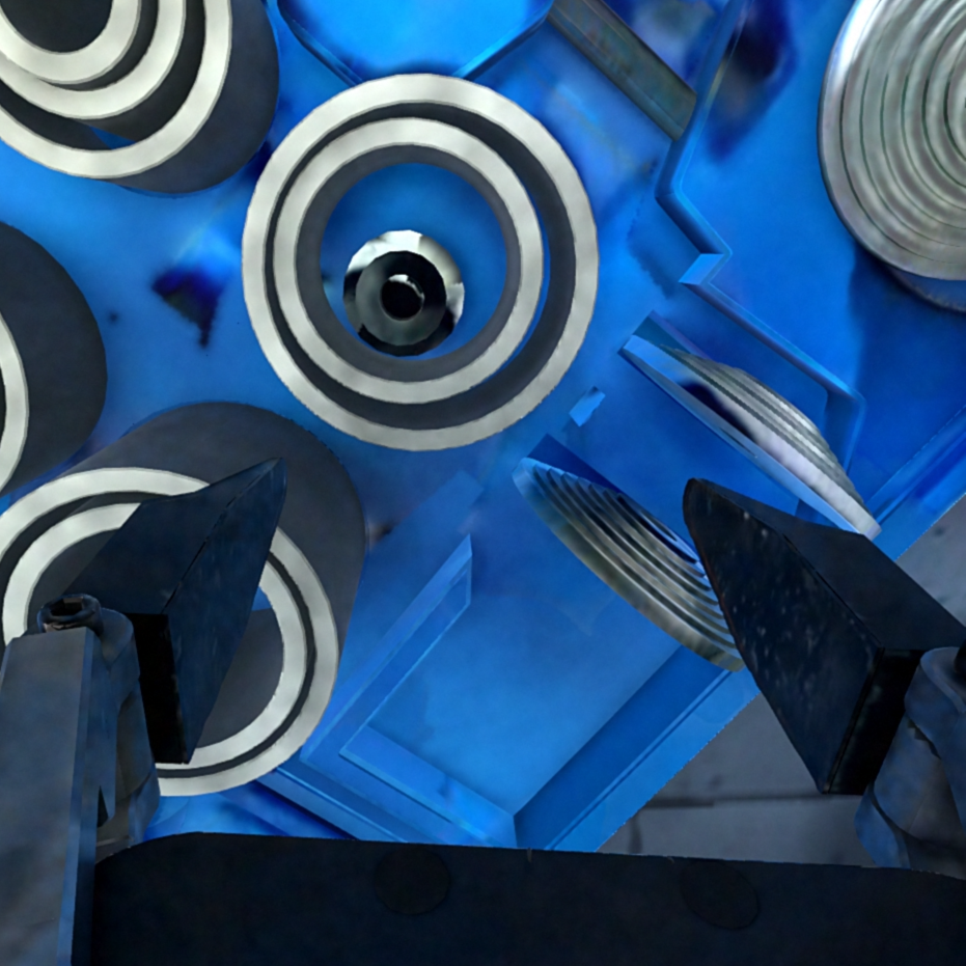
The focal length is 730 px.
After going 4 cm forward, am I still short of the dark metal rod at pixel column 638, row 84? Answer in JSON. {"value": true}
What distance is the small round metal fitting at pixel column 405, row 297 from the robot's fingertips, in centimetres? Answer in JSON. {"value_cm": 8.7}
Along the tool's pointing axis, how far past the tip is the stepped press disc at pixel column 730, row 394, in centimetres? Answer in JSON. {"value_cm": 4.6}
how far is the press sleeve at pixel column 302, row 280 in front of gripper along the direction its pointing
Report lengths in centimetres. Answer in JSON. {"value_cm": 6.7}
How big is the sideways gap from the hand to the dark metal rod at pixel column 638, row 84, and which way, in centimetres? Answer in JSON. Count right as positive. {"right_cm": 4.2}
